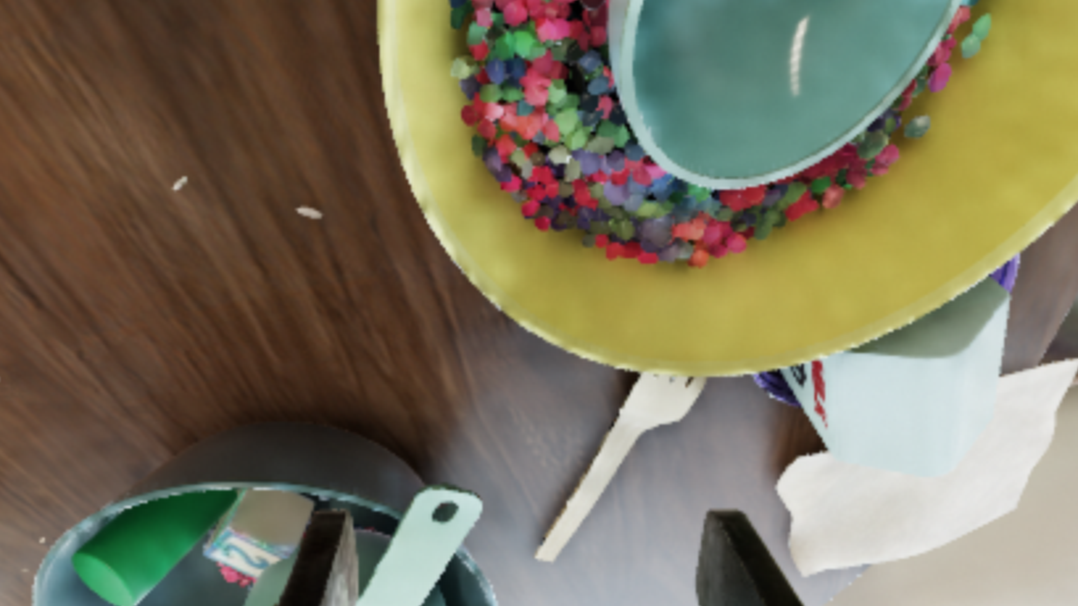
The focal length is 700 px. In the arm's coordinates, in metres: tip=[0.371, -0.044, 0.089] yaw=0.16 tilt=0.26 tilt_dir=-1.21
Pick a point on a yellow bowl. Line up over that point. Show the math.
Yellow bowl: pixel (847, 280)
Going straight down, the gripper lands at: (485, 241)
Error right in the image ≈ 0.102 m
Error up in the image ≈ 0.011 m, after correcting for the viewing angle (in raw pixels, the point is below the landing spot)
Image right, in the arm's axes = (cos(yaw), sin(yaw)) = (cos(0.16), sin(0.16)) = (0.987, 0.159)
Image up, in the arm's axes = (-sin(yaw), cos(yaw)) = (-0.159, 0.987)
Move = error right × image right + error up × image up = 0.102 × (0.987, 0.159) + 0.011 × (-0.159, 0.987) = (0.099, 0.027) m
Goal = tip + move = (0.371, -0.044) + (0.099, 0.027) = (0.470, -0.017) m
Distance to move = √(0.099² + 0.027²) = 0.103 m
Lined up to begin with (within 0.02 m)? 0.103 ≥ 0.02, so no
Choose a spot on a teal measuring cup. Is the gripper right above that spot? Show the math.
Teal measuring cup: pixel (401, 594)
Going straight down, the gripper lands at: (485, 241)
Error right in the image ≈ -0.034 m
Error up in the image ≈ -0.102 m
Image right, in the arm's axes = (cos(yaw), sin(yaw)) = (cos(0.16), sin(0.16)) = (0.987, 0.159)
Image up, in the arm's axes = (-sin(yaw), cos(yaw)) = (-0.159, 0.987)
Move = error right × image right + error up × image up = -0.034 × (0.987, 0.159) + (-0.102) × (-0.159, 0.987) = (-0.017, -0.106) m
Goal = tip + move = (0.371, -0.044) + (-0.017, -0.106) = (0.354, -0.150) m
Distance to move = √((-0.017)² + (-0.106)²) = 0.107 m
Lined up (within 0.02 m)? 0.107 ≥ 0.02, so no
